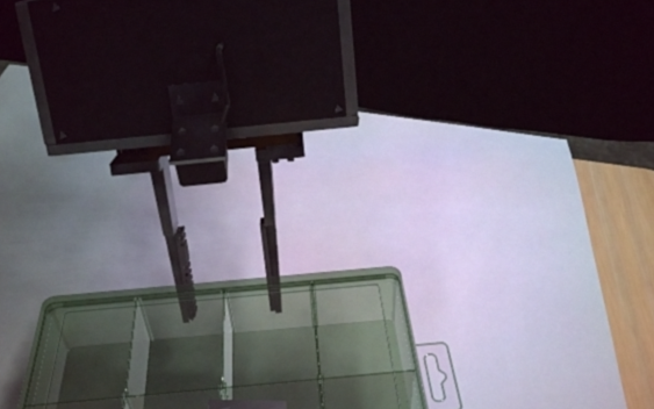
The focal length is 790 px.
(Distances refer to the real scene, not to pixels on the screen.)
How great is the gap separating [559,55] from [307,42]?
1.179 meters

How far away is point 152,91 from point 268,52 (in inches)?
2.41

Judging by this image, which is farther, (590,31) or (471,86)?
(471,86)

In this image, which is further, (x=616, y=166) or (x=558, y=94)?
(x=558, y=94)

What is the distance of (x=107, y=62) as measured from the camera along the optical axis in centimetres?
38.9

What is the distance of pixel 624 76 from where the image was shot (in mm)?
1494

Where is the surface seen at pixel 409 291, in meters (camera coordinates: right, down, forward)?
(0.056, 0.059, 0.536)

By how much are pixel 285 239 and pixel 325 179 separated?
7.6cm

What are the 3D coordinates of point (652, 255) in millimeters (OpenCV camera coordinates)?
(256, 40, 617)

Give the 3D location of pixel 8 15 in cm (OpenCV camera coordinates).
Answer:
(-61.6, -36.5, 152.8)

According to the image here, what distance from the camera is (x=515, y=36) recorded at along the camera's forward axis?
1.453 m

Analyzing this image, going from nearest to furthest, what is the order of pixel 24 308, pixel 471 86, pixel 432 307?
pixel 24 308 → pixel 432 307 → pixel 471 86

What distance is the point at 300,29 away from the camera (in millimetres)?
388

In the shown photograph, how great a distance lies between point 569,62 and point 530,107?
0.388ft

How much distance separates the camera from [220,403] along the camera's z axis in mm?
272

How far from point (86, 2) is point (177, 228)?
0.132 meters

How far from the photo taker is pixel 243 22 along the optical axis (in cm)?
38.6

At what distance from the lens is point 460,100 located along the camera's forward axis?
5.078ft

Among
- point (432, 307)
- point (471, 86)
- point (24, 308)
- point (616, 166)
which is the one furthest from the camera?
point (471, 86)

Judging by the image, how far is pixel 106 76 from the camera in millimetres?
391

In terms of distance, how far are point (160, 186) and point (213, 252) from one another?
5.15 inches

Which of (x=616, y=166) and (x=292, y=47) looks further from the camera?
(x=616, y=166)

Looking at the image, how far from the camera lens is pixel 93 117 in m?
0.397
